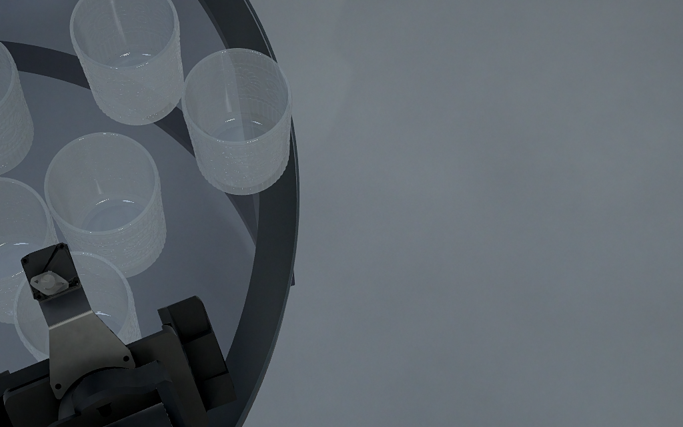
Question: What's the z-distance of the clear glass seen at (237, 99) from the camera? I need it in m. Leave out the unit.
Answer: 1.034

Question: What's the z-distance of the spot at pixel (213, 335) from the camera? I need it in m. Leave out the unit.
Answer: 0.798

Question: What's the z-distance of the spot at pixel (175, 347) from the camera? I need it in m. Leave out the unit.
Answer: 0.769

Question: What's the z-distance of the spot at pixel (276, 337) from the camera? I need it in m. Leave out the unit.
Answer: 0.989

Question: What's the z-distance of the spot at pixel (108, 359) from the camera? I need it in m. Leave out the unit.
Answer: 0.756

